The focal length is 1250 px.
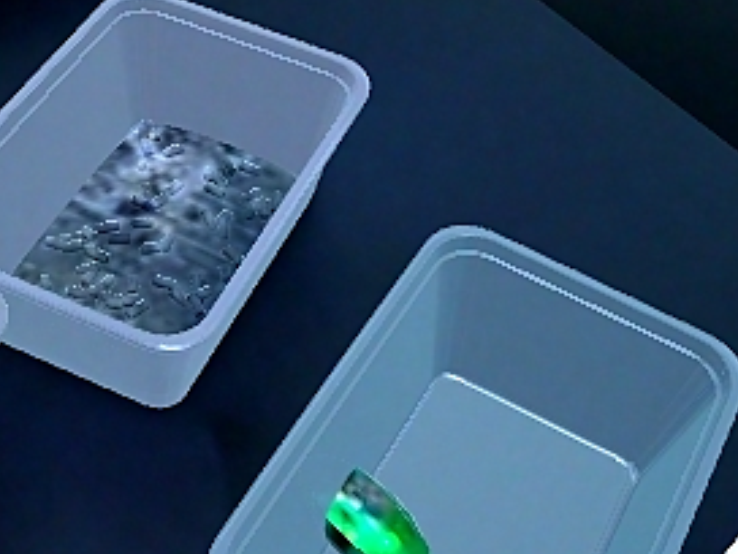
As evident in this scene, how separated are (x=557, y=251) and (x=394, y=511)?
0.161 meters

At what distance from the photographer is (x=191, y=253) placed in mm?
493

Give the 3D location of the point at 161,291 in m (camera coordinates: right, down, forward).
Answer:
(-0.080, 0.006, 0.479)

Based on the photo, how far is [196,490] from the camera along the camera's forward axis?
436 millimetres

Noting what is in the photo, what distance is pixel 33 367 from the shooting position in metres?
0.461

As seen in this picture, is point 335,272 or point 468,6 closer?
point 335,272

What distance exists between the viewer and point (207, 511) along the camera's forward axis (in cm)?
43.1

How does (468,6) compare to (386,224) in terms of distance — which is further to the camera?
(468,6)

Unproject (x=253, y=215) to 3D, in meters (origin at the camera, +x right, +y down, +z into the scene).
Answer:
(-0.048, -0.025, 0.511)

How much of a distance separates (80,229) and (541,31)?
0.866 ft

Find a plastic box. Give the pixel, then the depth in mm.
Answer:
(128, 42), 520 mm

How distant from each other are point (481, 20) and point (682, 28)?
0.104m

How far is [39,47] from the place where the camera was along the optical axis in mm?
577

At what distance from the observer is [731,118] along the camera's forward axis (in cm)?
60.1

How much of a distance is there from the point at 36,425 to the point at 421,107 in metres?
0.238

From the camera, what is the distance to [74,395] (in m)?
0.455

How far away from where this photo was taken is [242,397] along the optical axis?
1.521 ft
